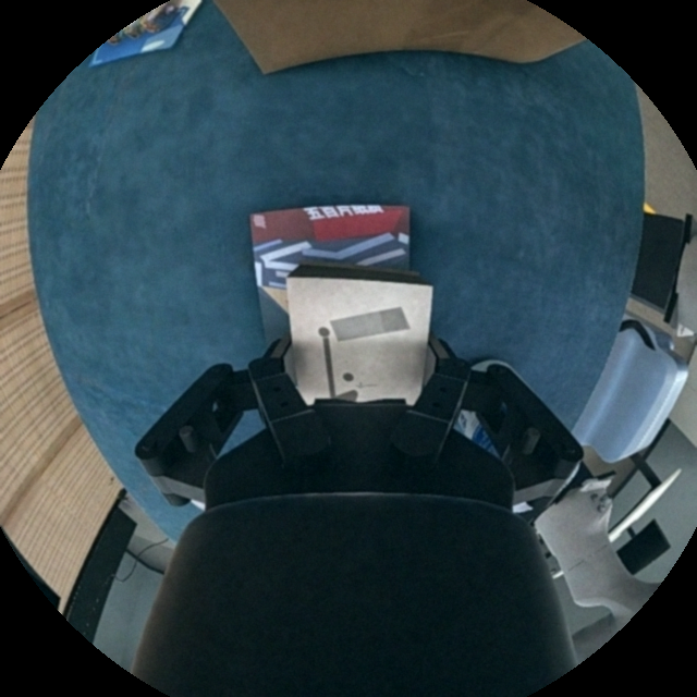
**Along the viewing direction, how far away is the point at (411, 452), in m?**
About 0.055 m.

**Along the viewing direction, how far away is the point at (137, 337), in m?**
About 0.193 m.

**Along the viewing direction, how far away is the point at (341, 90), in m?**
About 0.118 m.

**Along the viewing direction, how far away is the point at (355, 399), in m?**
About 0.146 m.

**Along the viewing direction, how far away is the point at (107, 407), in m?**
About 0.233 m.

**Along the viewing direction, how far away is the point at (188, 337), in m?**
About 0.195 m.

